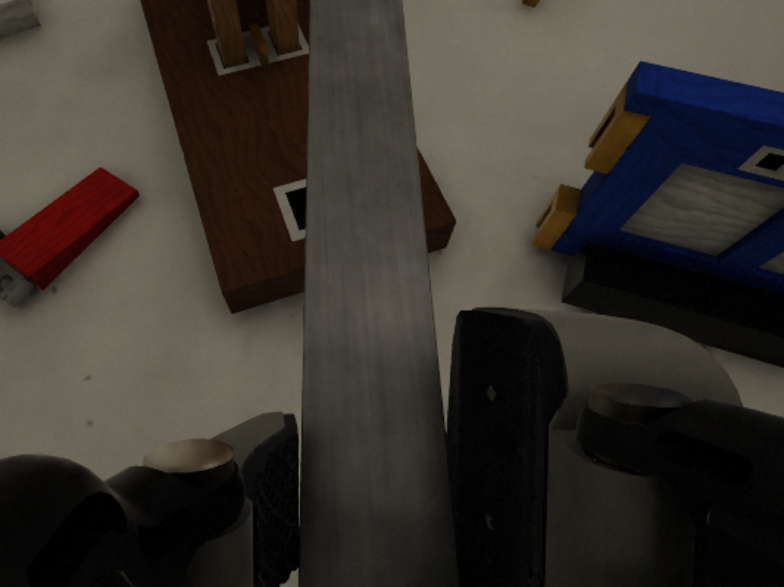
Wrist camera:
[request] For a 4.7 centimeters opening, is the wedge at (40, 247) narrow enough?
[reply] yes
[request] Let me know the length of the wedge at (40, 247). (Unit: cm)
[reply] 6.9 centimeters
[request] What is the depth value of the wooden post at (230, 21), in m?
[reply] 0.255 meters
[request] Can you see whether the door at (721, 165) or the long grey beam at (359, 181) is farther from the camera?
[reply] the door
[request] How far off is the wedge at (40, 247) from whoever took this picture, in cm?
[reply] 24.6 centimeters
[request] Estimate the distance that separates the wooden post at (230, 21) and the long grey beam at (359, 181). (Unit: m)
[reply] 0.193 meters
